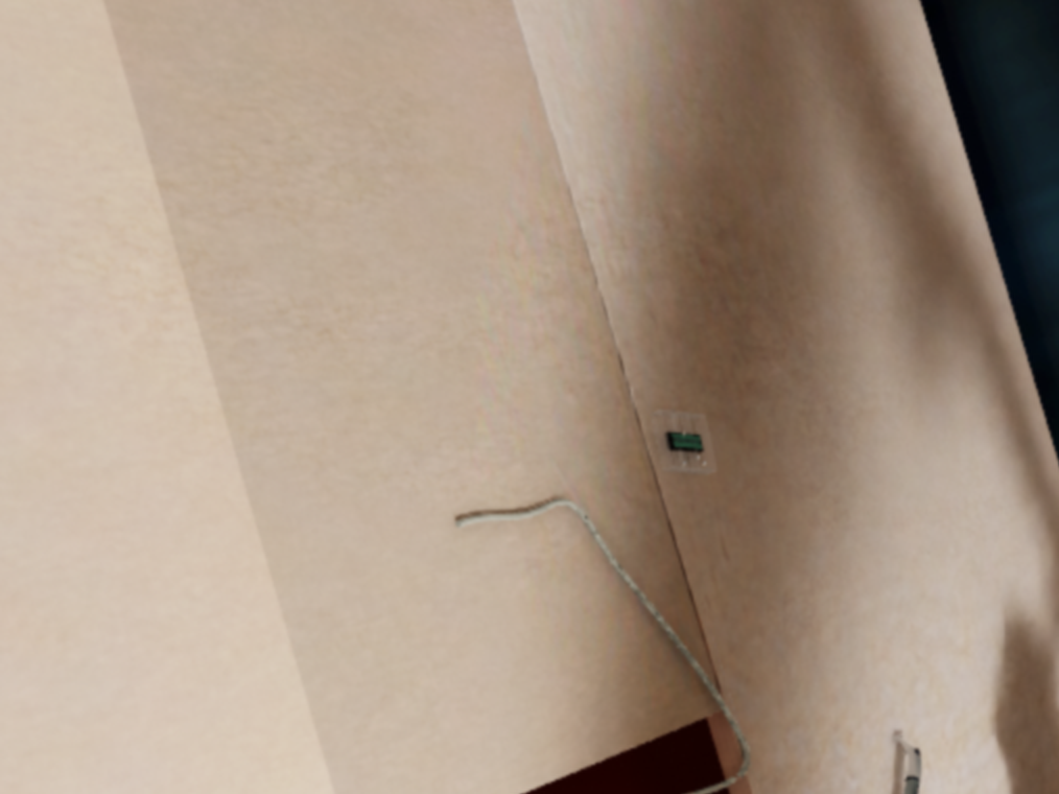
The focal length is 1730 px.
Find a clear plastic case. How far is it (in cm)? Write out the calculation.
Location: (690, 425)
Edges: (677, 411), (691, 474)
Size in pixels = √((691 - 677)² + (474 - 411)²) = 65 px
Real size ≈ 4.6 cm
Depth = focal length · real size / size in pixels = 1730 · 4.6 / 65 = 122.4 cm
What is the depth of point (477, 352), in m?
1.048
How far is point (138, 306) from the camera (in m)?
0.850
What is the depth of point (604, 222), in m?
1.190
